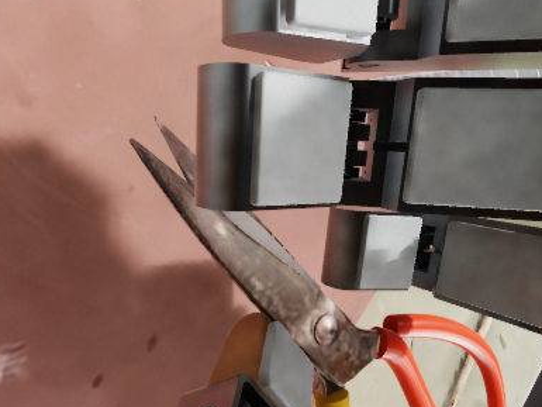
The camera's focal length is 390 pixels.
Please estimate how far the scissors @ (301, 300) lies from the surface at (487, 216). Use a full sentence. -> A straight line from the scissors @ (301, 300) to the surface at (487, 216) would be 6.0 cm long.
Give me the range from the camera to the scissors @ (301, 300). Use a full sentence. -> Judging by eye, the scissors @ (301, 300) are 13.0 cm from the camera.
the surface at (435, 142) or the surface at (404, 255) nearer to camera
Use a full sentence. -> Between the surface at (435, 142) and the surface at (404, 255), the lens is nearest to the surface at (435, 142).
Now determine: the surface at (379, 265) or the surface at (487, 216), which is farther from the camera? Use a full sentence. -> From the camera's viewpoint, the farther of the surface at (379, 265) and the surface at (487, 216) is the surface at (379, 265).
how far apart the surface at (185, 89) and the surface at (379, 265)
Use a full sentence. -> The Euclidean distance from the surface at (185, 89) to the surface at (379, 265) measures 12.4 cm.
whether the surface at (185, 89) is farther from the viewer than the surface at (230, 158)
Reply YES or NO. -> YES.
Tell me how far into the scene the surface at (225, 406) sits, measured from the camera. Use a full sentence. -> The z-distance from the camera to the surface at (225, 406) is 8.6 cm.
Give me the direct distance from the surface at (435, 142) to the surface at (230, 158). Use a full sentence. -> The surface at (230, 158) lies at a distance from the surface at (435, 142) of about 4.8 cm.
